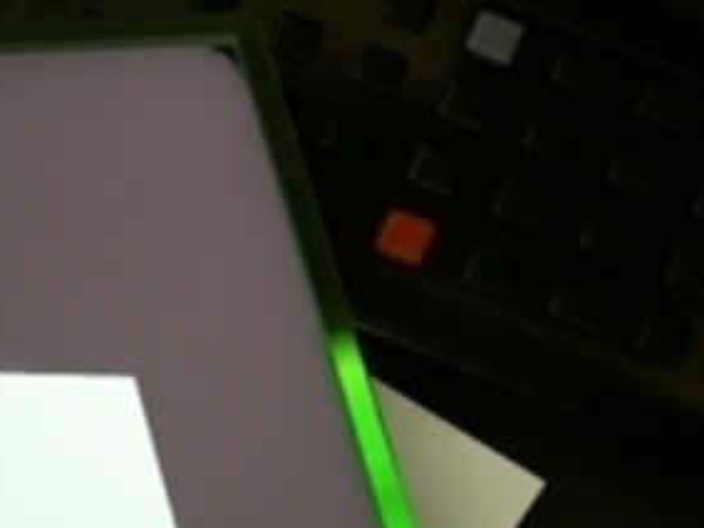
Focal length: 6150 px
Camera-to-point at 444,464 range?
72.9 centimeters.
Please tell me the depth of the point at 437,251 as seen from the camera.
72.3 centimeters.
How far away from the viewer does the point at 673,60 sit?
75.6 centimeters.
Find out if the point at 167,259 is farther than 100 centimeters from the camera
No.
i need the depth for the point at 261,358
68.8 centimeters.
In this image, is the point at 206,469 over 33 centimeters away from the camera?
Yes.
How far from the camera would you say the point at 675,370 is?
71.9 centimeters.
